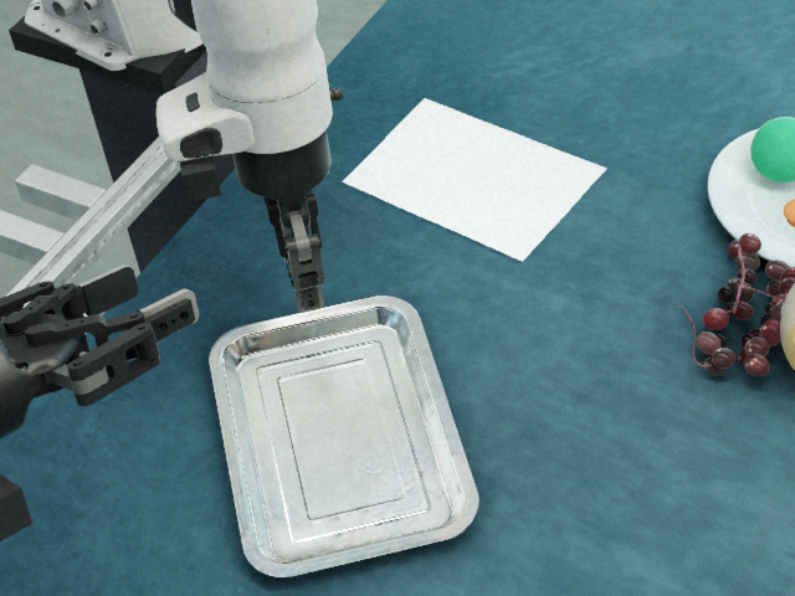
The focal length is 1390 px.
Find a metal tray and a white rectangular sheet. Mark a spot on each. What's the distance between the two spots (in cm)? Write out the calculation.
Metal tray: at (385, 436), depth ≈ 113.0 cm
White rectangular sheet: at (504, 180), depth ≈ 133.1 cm
Offset in the image plane ≈ 25.2 cm
Depth offset = 133.1 − 113.0 = 20.1 cm
Total distance = √(offset in the image plane² + depth offset²) = √(25.2² + 20.1²) = 32.2 cm
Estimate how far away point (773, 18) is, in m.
1.476
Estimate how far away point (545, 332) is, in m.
1.198
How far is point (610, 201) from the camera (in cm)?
130.3
